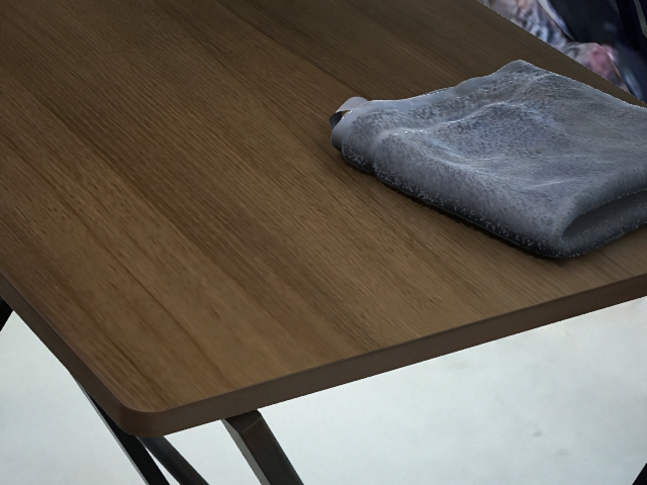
For this image, determine the depth of the grey towel at pixel (499,174). Use m.
1.22
For this image, determine the depth of the spot at pixel (387,476). Use m.
2.23
For this image, determine the depth of the spot at pixel (560,352). Use m.
2.46
For this image, determine the depth of the spot at pixel (235,67). Use m.
1.40
For this image, determine the depth of the spot at pixel (135,140). Use m.
1.30
For this image, determine the depth of the spot at pixel (104,124). Use m.
1.32
If I'm looking through this camera, how far away is the spot at pixel (113,46)? Use m.
1.42
